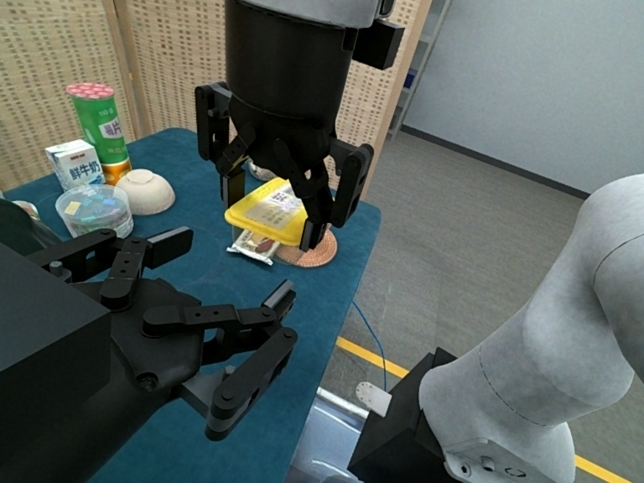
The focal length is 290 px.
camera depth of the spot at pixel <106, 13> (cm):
78.2
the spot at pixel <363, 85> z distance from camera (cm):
96.6
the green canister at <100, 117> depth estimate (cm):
54.4
